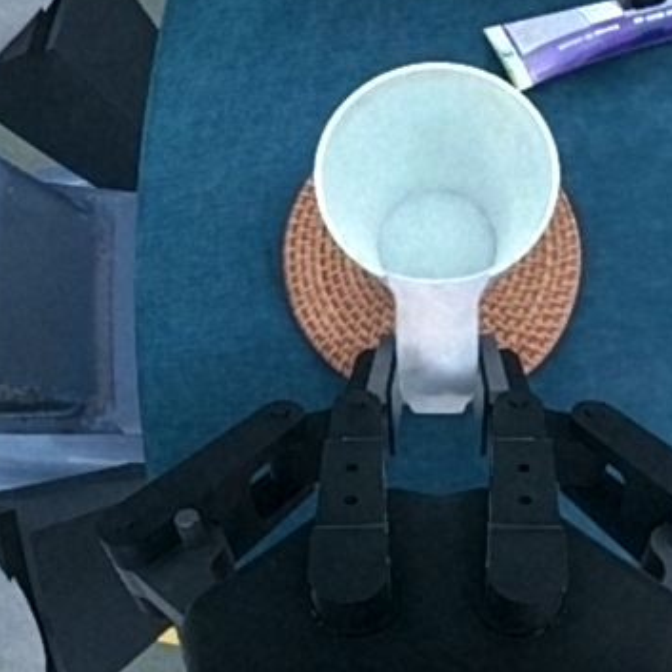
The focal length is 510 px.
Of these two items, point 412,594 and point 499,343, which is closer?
point 412,594

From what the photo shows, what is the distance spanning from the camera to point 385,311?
25.4 centimetres

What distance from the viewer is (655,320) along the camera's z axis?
233mm

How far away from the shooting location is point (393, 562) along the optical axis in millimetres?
82

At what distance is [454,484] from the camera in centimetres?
24.8

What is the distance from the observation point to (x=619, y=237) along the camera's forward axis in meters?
0.239

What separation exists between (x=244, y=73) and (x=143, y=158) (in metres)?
0.084

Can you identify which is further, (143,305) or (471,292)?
(143,305)

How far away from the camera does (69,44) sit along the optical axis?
34.8 centimetres

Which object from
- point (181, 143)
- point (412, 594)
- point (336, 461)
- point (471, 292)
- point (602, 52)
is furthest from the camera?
point (181, 143)

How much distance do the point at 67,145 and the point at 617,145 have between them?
0.544m

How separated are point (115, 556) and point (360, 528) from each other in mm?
49

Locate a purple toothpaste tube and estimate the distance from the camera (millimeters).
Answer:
(566, 44), 232 millimeters

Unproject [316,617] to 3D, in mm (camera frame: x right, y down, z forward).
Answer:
(-5, 44, 72)

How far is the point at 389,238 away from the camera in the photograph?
25.3 cm

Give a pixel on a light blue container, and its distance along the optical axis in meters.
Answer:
[446, 204], 0.248 meters

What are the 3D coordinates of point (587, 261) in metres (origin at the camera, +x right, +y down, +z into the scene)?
(0.131, -0.037, 0.242)

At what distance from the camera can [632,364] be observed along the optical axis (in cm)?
23.4

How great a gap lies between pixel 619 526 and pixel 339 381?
176mm
